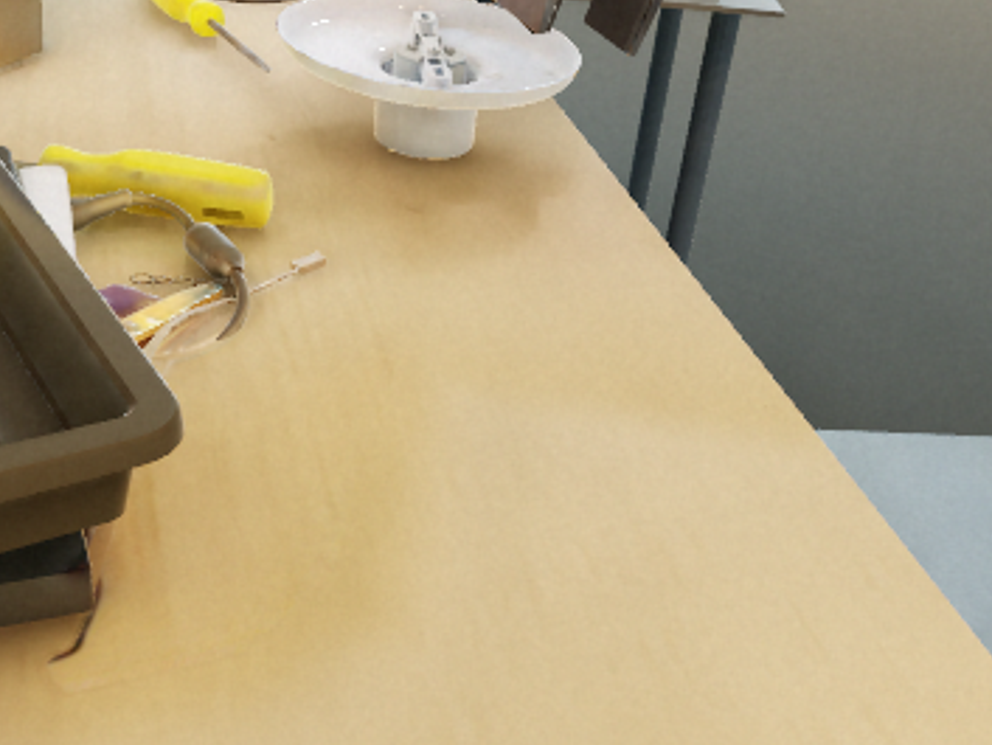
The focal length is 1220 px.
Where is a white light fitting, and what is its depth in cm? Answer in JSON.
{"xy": [397, 46], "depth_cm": 57.9}
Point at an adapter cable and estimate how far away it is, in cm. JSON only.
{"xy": [223, 254], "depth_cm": 44.9}
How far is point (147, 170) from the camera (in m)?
0.479
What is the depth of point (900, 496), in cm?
110.5
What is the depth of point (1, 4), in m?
0.585
